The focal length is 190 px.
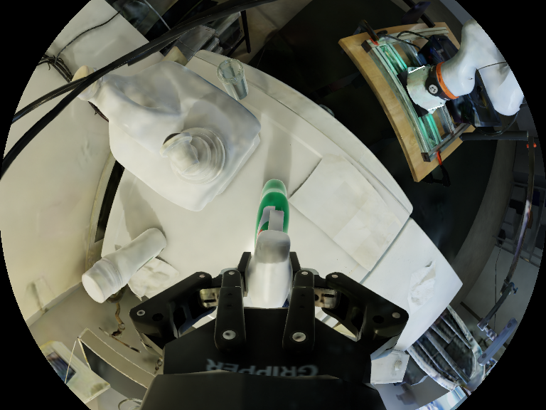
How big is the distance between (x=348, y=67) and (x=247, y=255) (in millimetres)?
1755

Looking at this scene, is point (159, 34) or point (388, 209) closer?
point (388, 209)

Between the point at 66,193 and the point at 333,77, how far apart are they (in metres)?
1.738

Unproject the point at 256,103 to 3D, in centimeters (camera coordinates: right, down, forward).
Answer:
(-3.5, -21.1, 35.3)

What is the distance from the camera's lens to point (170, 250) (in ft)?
1.368

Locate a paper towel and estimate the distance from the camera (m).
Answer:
[337, 179], 0.387 m

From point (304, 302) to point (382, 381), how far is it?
1.044 metres

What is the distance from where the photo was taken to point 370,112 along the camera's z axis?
1310 millimetres

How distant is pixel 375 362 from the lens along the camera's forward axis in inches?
21.59

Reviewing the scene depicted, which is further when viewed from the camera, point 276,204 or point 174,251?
point 174,251

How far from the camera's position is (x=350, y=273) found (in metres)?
0.441

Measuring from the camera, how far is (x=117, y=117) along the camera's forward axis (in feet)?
0.385

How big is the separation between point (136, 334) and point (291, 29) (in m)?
2.261

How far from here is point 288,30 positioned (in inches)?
44.83

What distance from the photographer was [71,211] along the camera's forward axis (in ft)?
1.055

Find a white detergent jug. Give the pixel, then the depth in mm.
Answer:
[197, 128], 172 mm

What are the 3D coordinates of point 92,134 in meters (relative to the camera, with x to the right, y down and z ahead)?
(-0.448, -0.176, 0.293)

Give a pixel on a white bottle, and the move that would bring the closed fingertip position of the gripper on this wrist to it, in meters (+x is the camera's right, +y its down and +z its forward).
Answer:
(153, 246), offset (-0.258, 0.042, 0.189)

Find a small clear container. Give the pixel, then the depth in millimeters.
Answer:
[238,87], 287 millimeters

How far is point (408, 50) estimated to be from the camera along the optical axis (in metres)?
0.434
